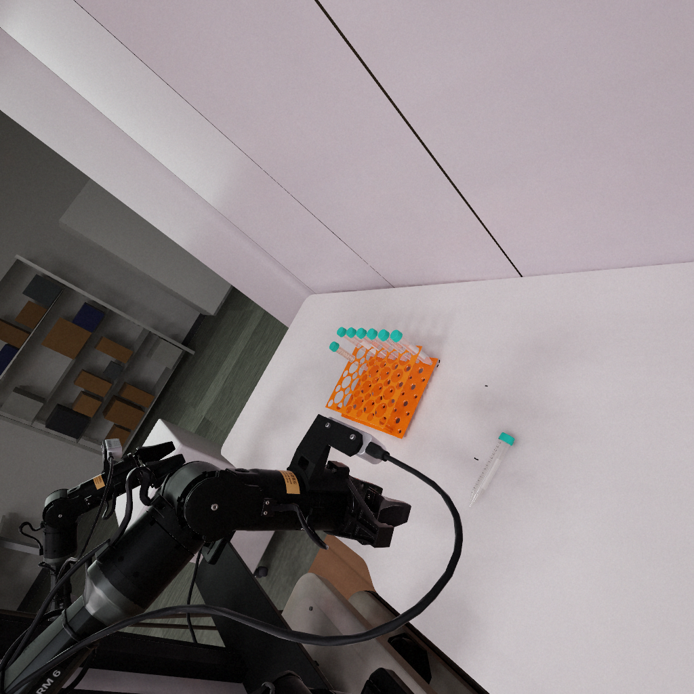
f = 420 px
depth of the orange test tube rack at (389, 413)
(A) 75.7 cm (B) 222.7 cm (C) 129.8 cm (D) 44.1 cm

(A)

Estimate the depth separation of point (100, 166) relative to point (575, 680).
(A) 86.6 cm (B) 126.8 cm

(A)

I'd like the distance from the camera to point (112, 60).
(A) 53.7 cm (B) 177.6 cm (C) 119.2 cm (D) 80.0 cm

(D)

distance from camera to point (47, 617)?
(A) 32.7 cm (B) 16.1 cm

(A)

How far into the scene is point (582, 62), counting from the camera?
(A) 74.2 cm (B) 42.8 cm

(B)

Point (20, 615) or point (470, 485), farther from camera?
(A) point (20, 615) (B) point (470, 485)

(A)

